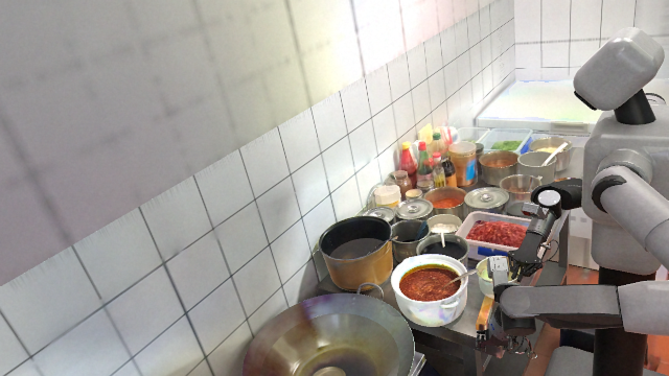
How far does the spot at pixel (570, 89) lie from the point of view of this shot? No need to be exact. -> around 8 ft
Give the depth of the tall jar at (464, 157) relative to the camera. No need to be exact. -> around 6 ft
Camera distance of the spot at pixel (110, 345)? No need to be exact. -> around 3 ft
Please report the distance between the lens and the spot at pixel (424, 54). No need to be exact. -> around 6 ft
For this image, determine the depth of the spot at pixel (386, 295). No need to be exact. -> around 5 ft
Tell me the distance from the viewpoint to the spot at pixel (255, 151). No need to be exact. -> around 4 ft
